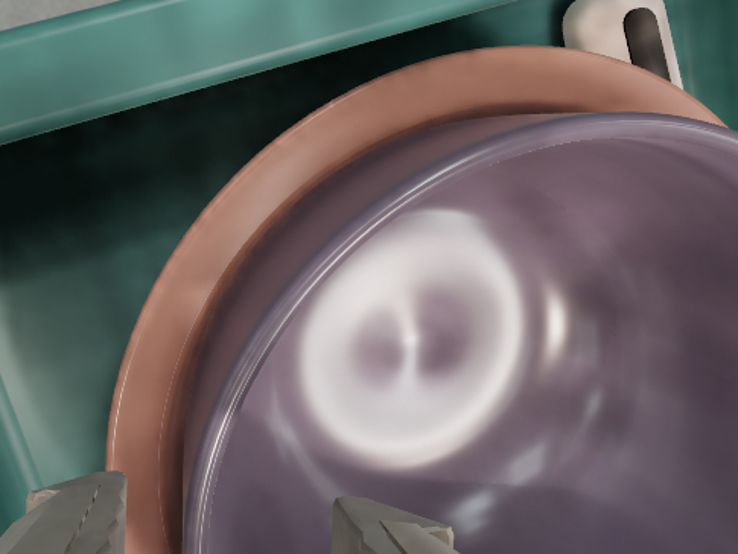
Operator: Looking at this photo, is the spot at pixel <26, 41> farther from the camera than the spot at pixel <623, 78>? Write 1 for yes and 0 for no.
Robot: 0
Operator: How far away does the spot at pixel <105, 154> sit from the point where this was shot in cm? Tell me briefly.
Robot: The camera is 16.2 cm from the spot at pixel <105, 154>.
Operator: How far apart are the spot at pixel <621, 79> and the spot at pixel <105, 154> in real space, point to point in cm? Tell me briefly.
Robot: Around 11.8 cm.
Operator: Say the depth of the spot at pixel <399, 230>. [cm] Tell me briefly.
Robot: Maybe 18.5 cm.
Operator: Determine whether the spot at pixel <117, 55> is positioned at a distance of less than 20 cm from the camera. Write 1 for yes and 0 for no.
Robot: 1
